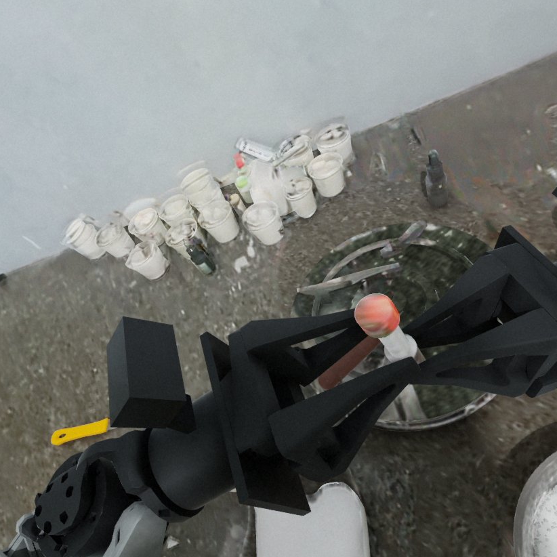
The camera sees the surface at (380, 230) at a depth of 21.1 inches.
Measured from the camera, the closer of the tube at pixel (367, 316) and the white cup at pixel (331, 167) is the tube.
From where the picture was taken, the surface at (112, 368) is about 7.2 inches away.
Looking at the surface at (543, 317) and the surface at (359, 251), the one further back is the surface at (359, 251).
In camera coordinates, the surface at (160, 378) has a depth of 6.8 inches.
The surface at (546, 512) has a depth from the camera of 13.2 inches.
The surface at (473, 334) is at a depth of 11.6 inches.
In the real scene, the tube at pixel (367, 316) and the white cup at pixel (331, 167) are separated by 18.7 inches, point to point.
